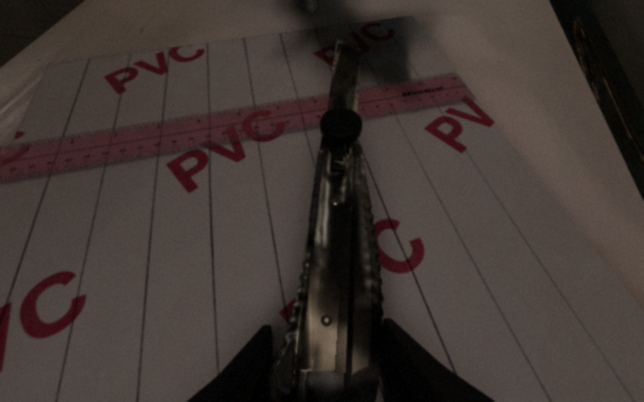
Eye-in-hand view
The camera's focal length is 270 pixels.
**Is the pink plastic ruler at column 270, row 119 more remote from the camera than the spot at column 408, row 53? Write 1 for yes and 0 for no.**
0

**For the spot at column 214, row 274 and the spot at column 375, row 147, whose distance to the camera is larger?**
spot at column 375, row 147

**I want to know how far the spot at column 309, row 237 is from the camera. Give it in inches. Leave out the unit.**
4.7

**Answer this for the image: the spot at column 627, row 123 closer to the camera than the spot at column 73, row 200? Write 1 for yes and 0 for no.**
0

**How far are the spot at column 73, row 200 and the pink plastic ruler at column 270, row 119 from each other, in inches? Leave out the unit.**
4.6

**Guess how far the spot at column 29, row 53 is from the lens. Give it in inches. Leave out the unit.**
8.9

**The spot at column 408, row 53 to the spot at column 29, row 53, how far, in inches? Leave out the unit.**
12.2

